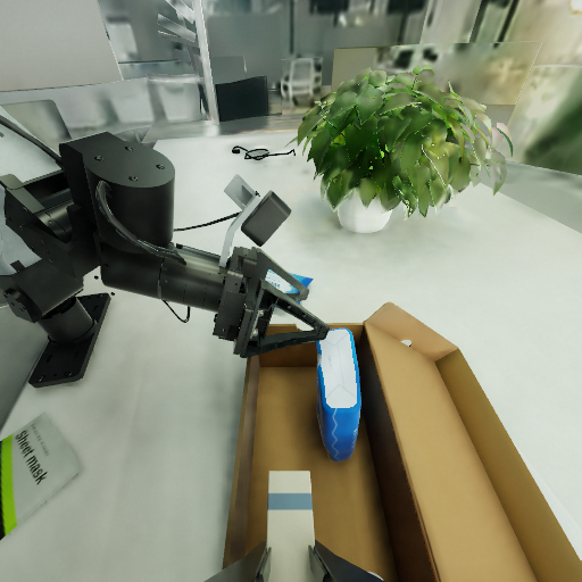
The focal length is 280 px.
Distance of the spot at pixel (568,459) from the lens?
31.9 centimeters
Which sits in front relative to the camera, the spot at pixel (250,523) or the green plant near (417,155)?
the spot at pixel (250,523)
Give me the range from the camera to the spot at pixel (439,460).
26.3 centimeters
